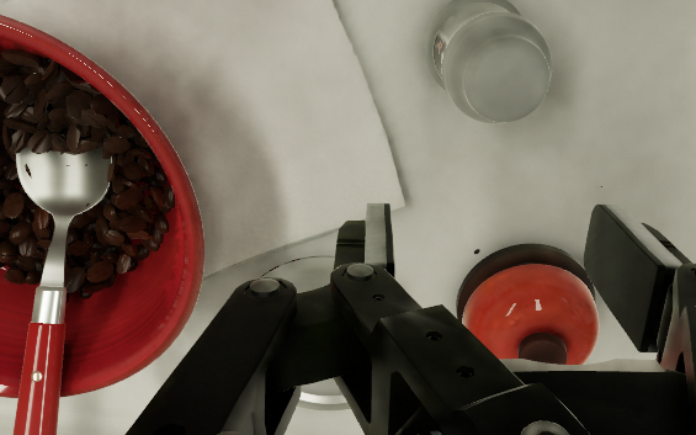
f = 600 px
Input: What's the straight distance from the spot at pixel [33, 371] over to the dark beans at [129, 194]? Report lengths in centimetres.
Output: 8.3 centimetres
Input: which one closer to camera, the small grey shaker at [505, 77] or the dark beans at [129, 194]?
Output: the small grey shaker
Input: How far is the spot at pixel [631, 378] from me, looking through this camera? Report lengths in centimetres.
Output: 9.2 centimetres
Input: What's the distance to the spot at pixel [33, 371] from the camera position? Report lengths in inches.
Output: 10.2 inches
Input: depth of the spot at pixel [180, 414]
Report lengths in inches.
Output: 3.4 inches
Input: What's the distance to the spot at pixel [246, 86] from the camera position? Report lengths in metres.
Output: 0.264 metres
